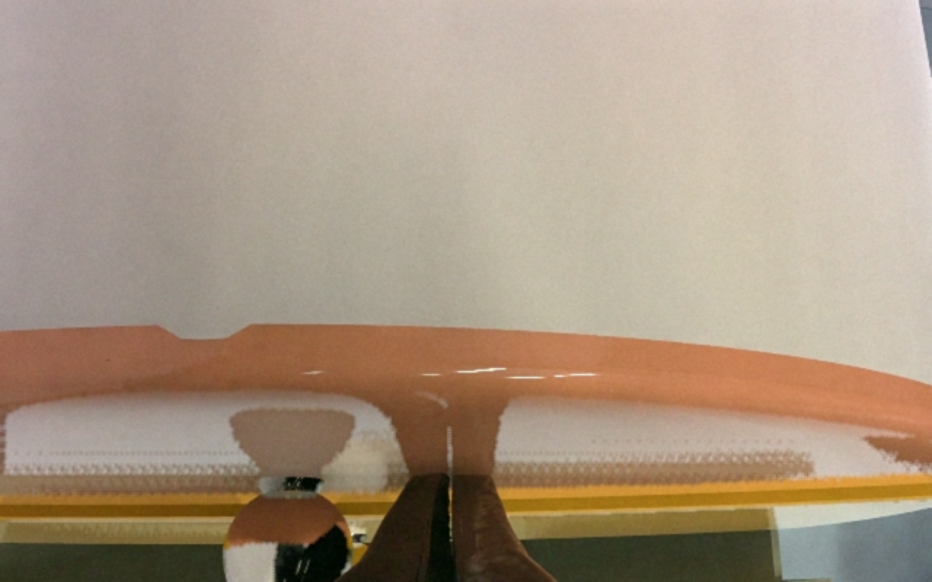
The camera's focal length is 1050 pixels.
Robot, how far forward along the gripper's pointing direction is the spot at pixel column 607, row 89 from your fingertips?
Answer: 1.0 centimetres
Is it a move to the right to line the TCP up with the spot at pixel column 749, row 156? Reply YES or NO.
Answer: YES
For the next grasp on the spot at pixel column 792, row 89, shift left or shift right?
Answer: right
Along the gripper's forward direction, how far do the fingertips have left to the spot at pixel column 749, row 156?
Answer: 0.9 centimetres
In the approach direction, what's the distance between the fingertips and the spot at pixel column 792, row 89?
Answer: 2.1 centimetres
How far to the side of the end effector does the spot at pixel column 607, row 89 lie?
Answer: right 1.8 centimetres
